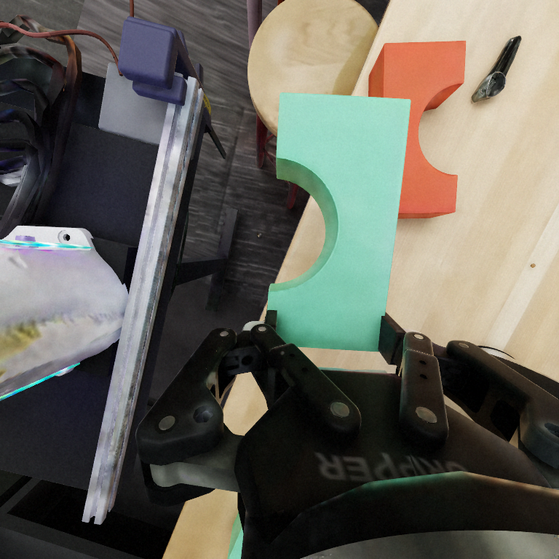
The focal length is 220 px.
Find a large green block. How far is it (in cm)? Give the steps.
Pixel: (351, 268)
Edges: (329, 349), (345, 95)
Apparent span = √((345 - 329)² + (349 - 95)²) = 255 px
True span ≈ 15.0 cm
Distance from the camera = focal length · true span / apparent span = 220 · 15.0 / 255 = 12.9 cm
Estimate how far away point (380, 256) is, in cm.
13.5
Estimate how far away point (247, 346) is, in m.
0.108
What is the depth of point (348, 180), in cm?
13.0
